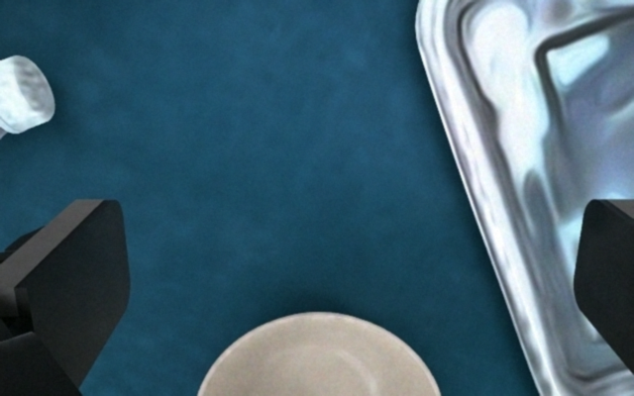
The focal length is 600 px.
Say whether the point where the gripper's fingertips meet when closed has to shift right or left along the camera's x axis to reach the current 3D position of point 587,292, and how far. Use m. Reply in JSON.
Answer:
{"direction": "right", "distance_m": 0.043}

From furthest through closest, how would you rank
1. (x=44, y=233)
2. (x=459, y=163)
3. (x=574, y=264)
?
(x=574, y=264), (x=459, y=163), (x=44, y=233)

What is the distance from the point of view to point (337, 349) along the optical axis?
319 mm

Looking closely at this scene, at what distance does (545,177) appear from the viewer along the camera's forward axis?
308 mm

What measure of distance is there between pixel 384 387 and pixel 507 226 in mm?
107

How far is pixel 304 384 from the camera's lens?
0.325m

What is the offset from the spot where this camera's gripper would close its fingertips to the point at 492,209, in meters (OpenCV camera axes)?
(0.080, -0.002, 0.176)

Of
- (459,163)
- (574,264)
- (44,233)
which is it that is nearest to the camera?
(44,233)

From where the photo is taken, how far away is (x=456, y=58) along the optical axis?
0.963ft

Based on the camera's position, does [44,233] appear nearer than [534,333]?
Yes

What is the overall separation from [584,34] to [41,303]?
28.9 cm

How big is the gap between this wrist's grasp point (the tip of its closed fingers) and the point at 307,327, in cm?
20.0

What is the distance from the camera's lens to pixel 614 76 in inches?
11.74

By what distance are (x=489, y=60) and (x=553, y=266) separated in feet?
0.373

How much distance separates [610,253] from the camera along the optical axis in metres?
0.101

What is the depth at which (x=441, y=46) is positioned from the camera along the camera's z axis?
280 mm

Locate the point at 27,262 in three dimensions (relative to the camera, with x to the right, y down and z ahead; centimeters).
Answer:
(-3.9, 0.9, 8.1)

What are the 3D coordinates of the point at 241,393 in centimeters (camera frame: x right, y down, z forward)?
(-4.0, 10.2, 31.3)

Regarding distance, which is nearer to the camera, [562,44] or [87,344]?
[87,344]

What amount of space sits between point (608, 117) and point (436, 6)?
4.22 inches

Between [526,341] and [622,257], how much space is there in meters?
0.227

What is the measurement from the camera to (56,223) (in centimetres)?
9.5

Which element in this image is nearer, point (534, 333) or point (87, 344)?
point (87, 344)

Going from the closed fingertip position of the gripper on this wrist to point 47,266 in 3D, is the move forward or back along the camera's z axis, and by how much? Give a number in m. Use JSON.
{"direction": "back", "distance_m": 0.039}

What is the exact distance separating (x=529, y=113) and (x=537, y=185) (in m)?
0.038

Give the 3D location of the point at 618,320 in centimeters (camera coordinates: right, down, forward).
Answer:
(4.9, 2.0, 9.8)

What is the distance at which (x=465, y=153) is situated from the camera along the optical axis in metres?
0.289
